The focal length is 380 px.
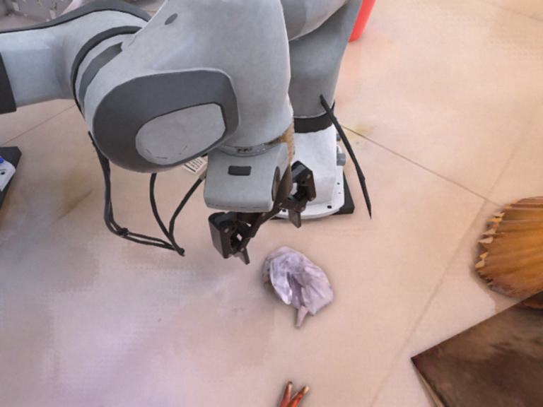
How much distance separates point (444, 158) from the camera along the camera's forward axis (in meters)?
0.777

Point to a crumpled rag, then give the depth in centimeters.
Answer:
(313,283), 57.0 centimeters

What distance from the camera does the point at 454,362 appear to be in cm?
53.0

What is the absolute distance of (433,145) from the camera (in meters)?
0.800

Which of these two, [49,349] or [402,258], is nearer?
[49,349]

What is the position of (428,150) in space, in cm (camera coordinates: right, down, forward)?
(32.3, -10.9, 78.9)

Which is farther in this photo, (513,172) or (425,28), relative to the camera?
(425,28)

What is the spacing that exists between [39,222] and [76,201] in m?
0.067

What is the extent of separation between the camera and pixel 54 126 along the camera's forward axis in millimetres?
793

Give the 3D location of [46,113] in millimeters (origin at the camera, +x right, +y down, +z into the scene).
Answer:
(-480, -192, 816)

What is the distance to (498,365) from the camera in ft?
1.738

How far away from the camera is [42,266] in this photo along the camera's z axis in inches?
23.58

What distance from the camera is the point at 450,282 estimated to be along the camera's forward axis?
607 millimetres

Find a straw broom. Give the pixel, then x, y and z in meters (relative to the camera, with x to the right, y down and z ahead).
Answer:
(505,258), at (0.363, 0.086, 0.593)

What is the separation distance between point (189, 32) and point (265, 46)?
5.7cm

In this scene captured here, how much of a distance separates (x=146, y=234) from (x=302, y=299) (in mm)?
282

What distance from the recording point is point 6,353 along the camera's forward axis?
518 millimetres

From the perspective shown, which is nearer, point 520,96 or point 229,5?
point 229,5

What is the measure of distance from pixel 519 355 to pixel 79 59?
0.643 m
